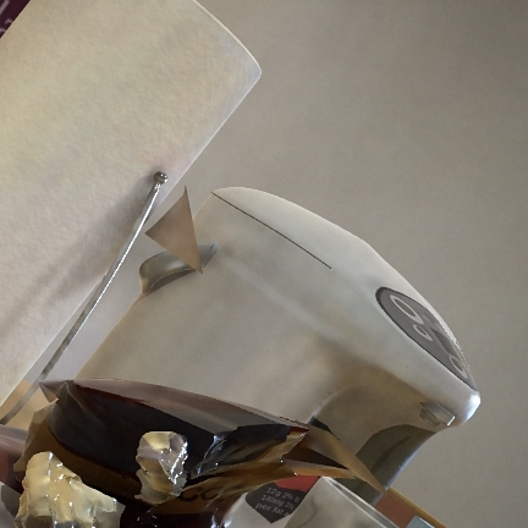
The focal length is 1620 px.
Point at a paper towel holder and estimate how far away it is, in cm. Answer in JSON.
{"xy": [159, 177], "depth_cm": 94.0}
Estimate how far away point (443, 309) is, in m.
1.662
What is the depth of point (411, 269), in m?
1.610
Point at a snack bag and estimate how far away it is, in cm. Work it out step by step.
Location: (193, 440)
Opposite edges: (23, 452), (350, 452)
Size in the image = 350 - 23 = 327 px
Physical size: about 14.7 cm
Depth = focal length * physical size / size in the image = 1620 * 14.7 / 327 = 72.8 cm
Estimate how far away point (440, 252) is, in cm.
162.1
